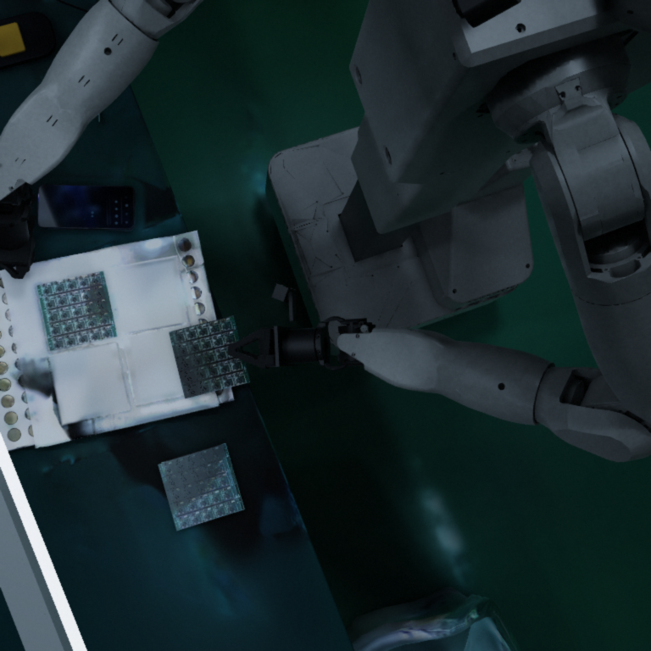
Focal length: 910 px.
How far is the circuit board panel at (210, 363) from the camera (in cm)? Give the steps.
Real size ≈ 11.7 cm
Endpoints: (200, 323), (217, 390)
Size in the image = √((217 - 200)² + (390 - 323)²) = 69 px
Distance from the camera = focal length × real size / size in the image = 910 × 11.7 / 69 = 154.3 cm
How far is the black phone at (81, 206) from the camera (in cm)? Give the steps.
Real size ≈ 16.4 cm
Endpoints: (37, 206), (134, 208)
Size in the image = √((134 - 37)² + (208 - 206)²) = 97 px
Distance from the camera = focal length × real size / size in the image = 910 × 16.4 / 97 = 153.9 cm
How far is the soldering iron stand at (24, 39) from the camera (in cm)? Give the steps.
Real size ≈ 8.6 cm
Endpoints: (18, 15), (30, 61)
Size in the image = √((30 - 18)² + (61 - 15)²) = 48 px
Distance from the camera = focal length × real size / size in the image = 910 × 8.6 / 48 = 163.0 cm
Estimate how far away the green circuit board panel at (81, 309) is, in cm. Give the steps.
Real size ≈ 11.4 cm
Endpoints: (43, 318), (110, 303)
Size in the image = √((110 - 43)² + (318 - 303)²) = 69 px
Distance from the camera = focal length × real size / size in the image = 910 × 11.4 / 69 = 150.3 cm
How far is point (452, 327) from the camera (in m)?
2.423
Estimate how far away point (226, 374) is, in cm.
154.8
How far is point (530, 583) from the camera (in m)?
2.364
